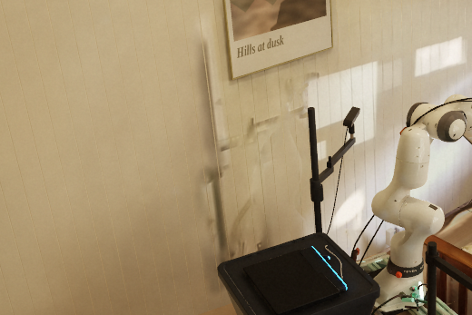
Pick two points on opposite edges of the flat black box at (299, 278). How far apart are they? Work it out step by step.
Actual span ≈ 27.0 cm
Opposite edges: (258, 294), (331, 267)
Span in the image = √((331 - 258)² + (294 - 267)²) = 78 px
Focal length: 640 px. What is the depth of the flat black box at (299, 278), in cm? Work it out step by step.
Depth = focal length · actual span / span in the image = 640 · 27.0 / 78 = 221.5 cm
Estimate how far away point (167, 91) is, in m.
2.78
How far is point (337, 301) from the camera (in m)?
2.02
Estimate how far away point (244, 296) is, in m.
2.09
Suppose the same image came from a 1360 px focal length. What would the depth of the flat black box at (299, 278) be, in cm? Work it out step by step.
Depth = focal length · actual span / span in the image = 1360 · 27.0 / 78 = 470.8 cm
